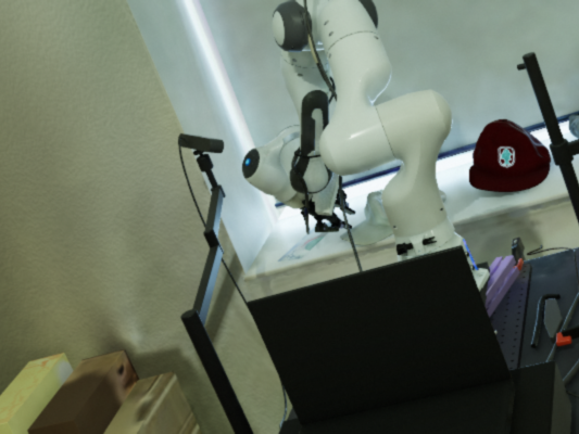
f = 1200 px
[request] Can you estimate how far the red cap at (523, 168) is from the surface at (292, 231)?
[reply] around 0.64 meters
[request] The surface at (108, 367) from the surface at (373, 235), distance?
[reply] around 0.74 meters
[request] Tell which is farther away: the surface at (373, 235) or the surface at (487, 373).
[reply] the surface at (373, 235)
